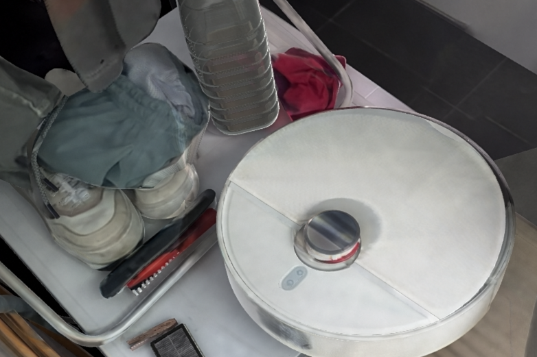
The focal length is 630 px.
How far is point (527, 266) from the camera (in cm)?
80.2
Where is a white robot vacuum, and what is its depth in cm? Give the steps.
Pixel: (317, 231)
Endpoints: (217, 236), (515, 236)
Apparent size = 515 - 217 = 298 px
True size ~ 34.0 cm
Depth = focal length * true size / apparent size = 630 * 34.0 / 298 = 71.9 cm
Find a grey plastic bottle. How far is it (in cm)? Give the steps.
Pixel: (218, 50)
Endpoints: (191, 60), (268, 41)
Apparent size = sqrt((268 - 191)**2 + (60 - 41)**2) = 79 px
True size ~ 9.9 cm
Depth = focal length * true size / apparent size = 630 * 9.9 / 79 = 78.9 cm
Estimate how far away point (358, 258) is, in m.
0.70
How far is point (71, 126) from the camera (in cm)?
79.8
